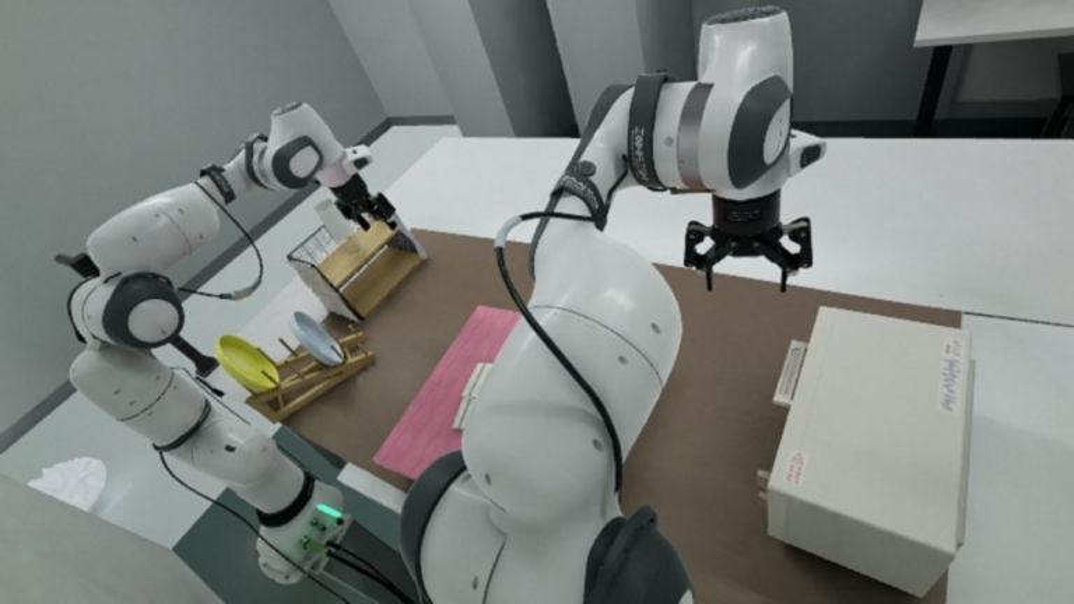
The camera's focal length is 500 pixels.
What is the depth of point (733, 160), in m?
0.42
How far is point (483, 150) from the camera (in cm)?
213.7
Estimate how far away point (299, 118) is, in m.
1.01
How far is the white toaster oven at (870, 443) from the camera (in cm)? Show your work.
True size ≈ 38.8 cm
Opposite edges: (850, 568), (892, 317)
Size in the image = √((892 − 850)² + (568 − 317)²) = 254 px
Depth = focal length × true size ÷ size in the image = 500 × 38.8 ÷ 254 = 76.4 cm
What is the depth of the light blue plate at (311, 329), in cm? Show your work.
True size ≈ 16.9 cm
Opposite edges: (291, 316), (338, 363)
Size in the image = √((338 − 291)² + (363 − 316)²) = 66 px
Depth = focal length × true size ÷ size in the image = 500 × 16.9 ÷ 66 = 128.0 cm
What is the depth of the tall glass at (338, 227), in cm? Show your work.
True size ≈ 18.6 cm
Opposite edges: (321, 201), (357, 254)
Size in the image = √((357 − 321)² + (254 − 201)²) = 64 px
Depth = focal length × true size ÷ size in the image = 500 × 18.6 ÷ 64 = 145.3 cm
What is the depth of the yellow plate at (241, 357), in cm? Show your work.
True size ≈ 17.8 cm
Opposite edges: (218, 341), (273, 387)
Size in the image = √((273 − 218)² + (387 − 341)²) = 72 px
Depth = focal length × true size ÷ size in the image = 500 × 17.8 ÷ 72 = 123.6 cm
